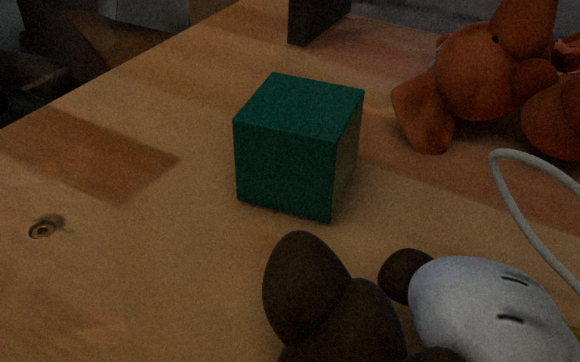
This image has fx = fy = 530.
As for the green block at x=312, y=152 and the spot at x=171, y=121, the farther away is the spot at x=171, y=121.
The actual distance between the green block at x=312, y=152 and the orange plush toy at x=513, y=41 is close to 8.0 cm.
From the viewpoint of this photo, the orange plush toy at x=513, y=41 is 16.8 cm away.
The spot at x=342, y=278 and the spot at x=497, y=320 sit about 2.7 cm from each other.
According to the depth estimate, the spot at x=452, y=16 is 24.9 cm from the camera.
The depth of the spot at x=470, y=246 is 14.7 cm.
